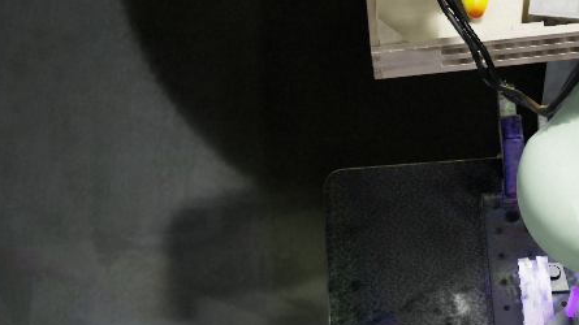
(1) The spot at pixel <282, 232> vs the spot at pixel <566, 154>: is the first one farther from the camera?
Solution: Yes.
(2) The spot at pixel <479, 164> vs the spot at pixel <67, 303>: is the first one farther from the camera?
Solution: No.
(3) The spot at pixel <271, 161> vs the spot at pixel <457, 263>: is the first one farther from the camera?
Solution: Yes.
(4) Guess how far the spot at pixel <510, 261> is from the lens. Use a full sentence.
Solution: From the viewpoint of this photo, the spot at pixel <510, 261> is 131 cm away.
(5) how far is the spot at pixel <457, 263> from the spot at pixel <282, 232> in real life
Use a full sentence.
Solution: The spot at pixel <457, 263> lies at a distance from the spot at pixel <282, 232> of about 88 cm.
